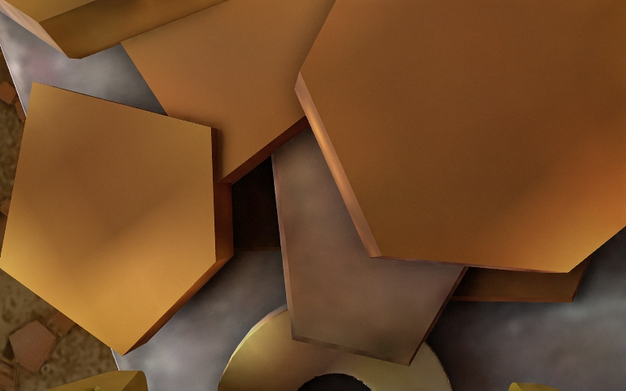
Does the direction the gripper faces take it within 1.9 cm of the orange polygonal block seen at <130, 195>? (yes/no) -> No.
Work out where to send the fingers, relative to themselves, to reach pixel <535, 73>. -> 3.3 cm to the right, then 5.0 cm up, then 2.1 cm forward.
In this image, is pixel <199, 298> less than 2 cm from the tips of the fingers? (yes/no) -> No.
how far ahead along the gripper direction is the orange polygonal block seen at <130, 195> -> 1.8 cm.
